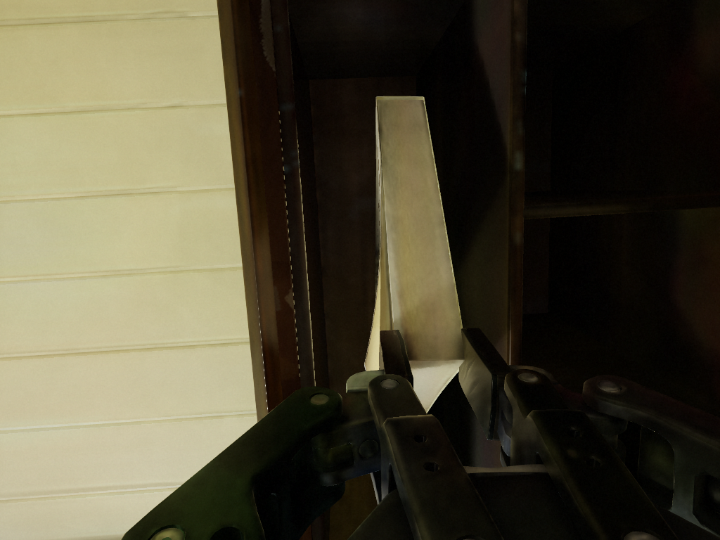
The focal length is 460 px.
How far must I push the gripper forward so the fingertips line up with pixel <303, 245> (m)?
0.049 m
Going 0.095 m along the direction the fingers point: short of pixel <299, 230> still?
no
Side of pixel <619, 142> with respect to the end effector: left or right?
right
How far to the side of the end effector does pixel <303, 245> lie (m)?
left 0.048 m
Quick one: lateral offset from the jaws to pixel <299, 230> (m)?
left 0.050 m
how far ahead of the gripper tips is pixel <619, 142> along its axis
Use m.
0.188 m
Based on the wrist camera, what up or down move of the end effector aligns it with pixel <619, 142> (m)?
up 0.077 m
